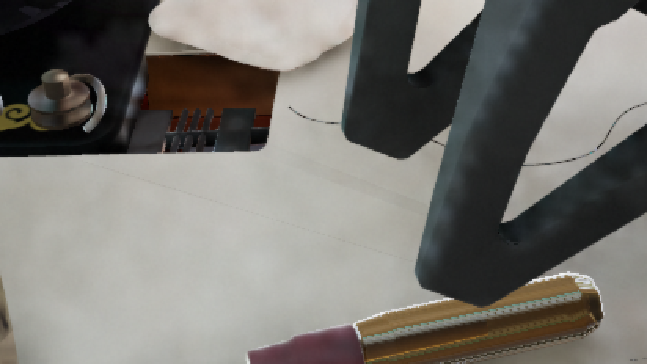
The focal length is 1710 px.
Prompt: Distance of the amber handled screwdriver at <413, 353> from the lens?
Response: 30.5 cm

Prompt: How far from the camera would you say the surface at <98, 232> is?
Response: 35.5 cm

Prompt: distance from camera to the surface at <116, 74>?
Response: 40.3 cm

